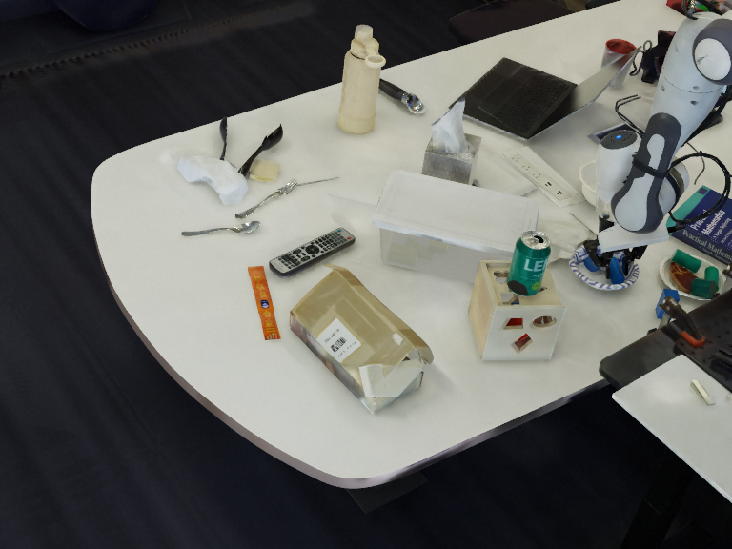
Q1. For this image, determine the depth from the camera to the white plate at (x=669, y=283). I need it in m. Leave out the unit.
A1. 2.2

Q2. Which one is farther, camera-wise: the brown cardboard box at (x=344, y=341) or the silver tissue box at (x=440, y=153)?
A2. silver tissue box

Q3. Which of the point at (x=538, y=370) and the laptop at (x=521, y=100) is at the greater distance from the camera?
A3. laptop at (x=521, y=100)

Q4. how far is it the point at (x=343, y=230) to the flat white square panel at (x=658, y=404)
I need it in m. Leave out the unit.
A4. 0.8

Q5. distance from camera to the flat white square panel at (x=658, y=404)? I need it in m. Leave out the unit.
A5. 1.7

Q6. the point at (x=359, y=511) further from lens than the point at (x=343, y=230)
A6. yes

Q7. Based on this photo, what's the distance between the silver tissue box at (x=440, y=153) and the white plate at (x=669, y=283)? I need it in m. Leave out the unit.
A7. 0.6

